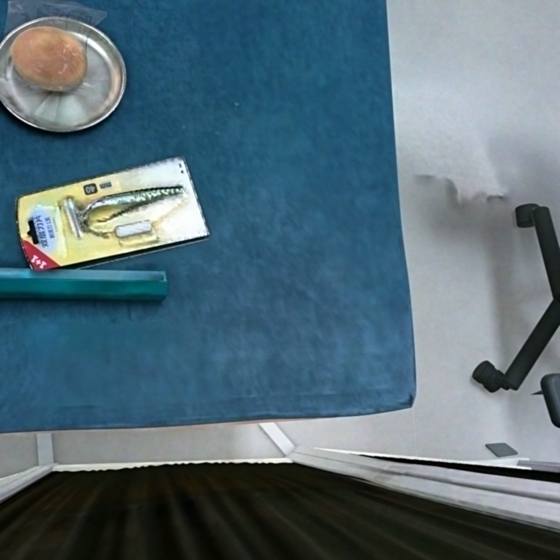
What's the depth of the teal trough at (50, 279) in this frame?
[1] 0.571 m
[2] 2.732 m
[3] 5.976 m
[4] 1.249 m
1
Please report the distance between the lens and the packaged razor at (81, 208).
[1] 0.640 m
[2] 1.059 m
1
Let me know the depth of the spot at (82, 337).
[1] 0.300 m
[2] 0.622 m
2
What is the depth value of the wrapped bun at (57, 60)?
[1] 0.311 m
[2] 0.634 m
[3] 1.291 m
[4] 0.153 m
2
the depth at the spot at (81, 161)?
[1] 0.661 m
[2] 1.104 m
[3] 1.844 m
1
Is the spot at (234, 205) at a shallower depth than the spot at (437, 488)?
[1] Yes
[2] No
2
How far does the camera sit from the spot at (41, 281)?
[1] 1.048 m
[2] 0.570 m
[3] 0.310 m
[4] 1.928 m
2
